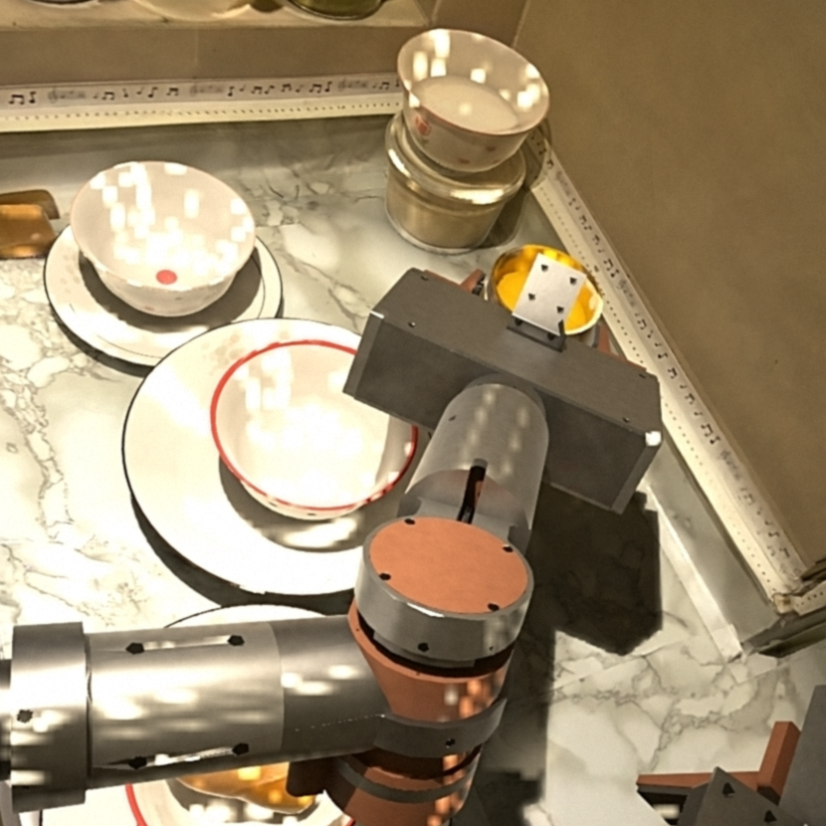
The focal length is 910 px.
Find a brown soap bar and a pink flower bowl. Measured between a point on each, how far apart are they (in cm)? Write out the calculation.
Brown soap bar: at (7, 241), depth ≈ 59.4 cm
Pink flower bowl: at (457, 100), depth ≈ 66.3 cm
Offset in the image plane ≈ 31.7 cm
Depth offset = 66.3 - 59.4 = 6.9 cm
Straight-line distance = sqrt(offset in the image plane^2 + depth offset^2) = sqrt(31.7^2 + 6.9^2) = 32.4 cm
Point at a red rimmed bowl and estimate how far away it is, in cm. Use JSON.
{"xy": [318, 429], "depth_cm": 58.2}
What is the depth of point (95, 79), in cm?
59.9
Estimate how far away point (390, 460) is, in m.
0.554
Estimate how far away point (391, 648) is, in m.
0.276
